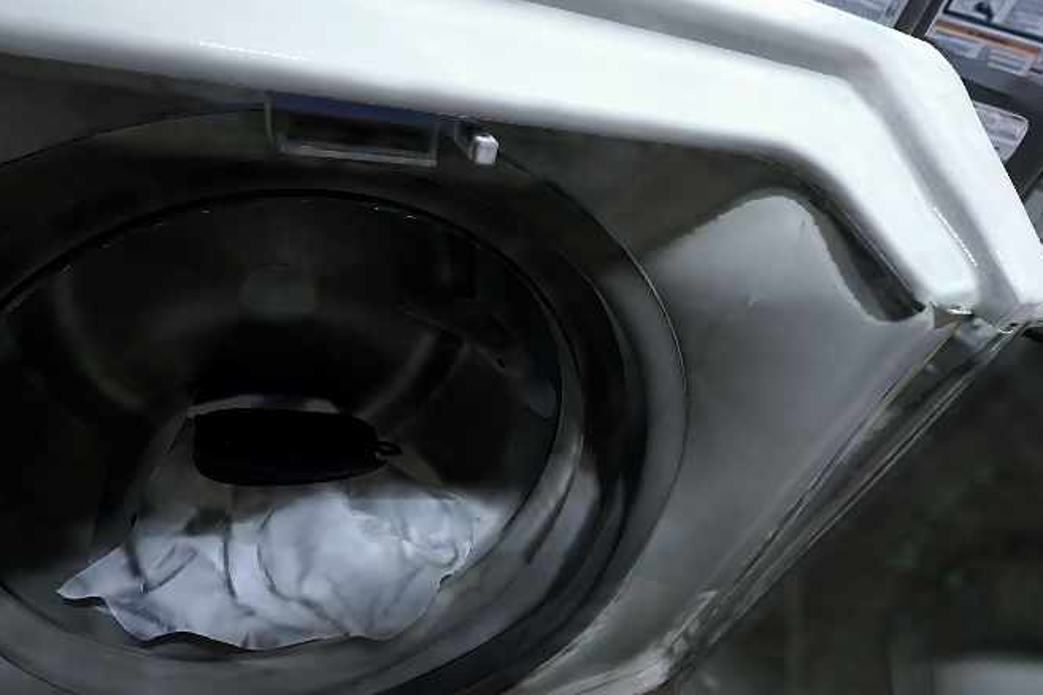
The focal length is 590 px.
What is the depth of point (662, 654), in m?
0.52
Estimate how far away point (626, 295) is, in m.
0.34
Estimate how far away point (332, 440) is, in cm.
54.7
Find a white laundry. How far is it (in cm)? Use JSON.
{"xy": [332, 568], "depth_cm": 48.2}
